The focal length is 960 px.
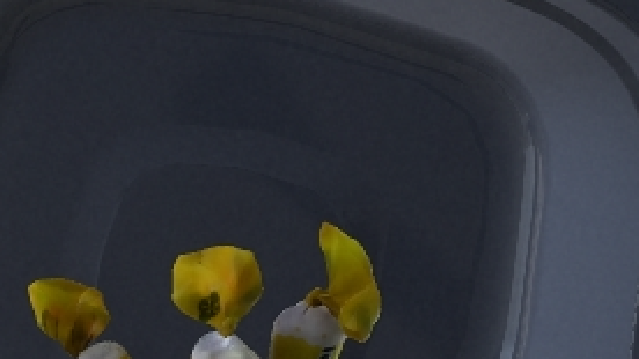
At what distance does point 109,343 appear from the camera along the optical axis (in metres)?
0.199

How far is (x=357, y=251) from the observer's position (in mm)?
195

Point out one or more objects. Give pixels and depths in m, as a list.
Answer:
- sweet [65, 318]: 0.195 m

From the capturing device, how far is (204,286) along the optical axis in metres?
0.181

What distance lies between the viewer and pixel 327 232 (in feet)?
0.640

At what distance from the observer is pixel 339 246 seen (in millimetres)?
194

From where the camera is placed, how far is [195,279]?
0.597ft

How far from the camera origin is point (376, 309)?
0.195 metres
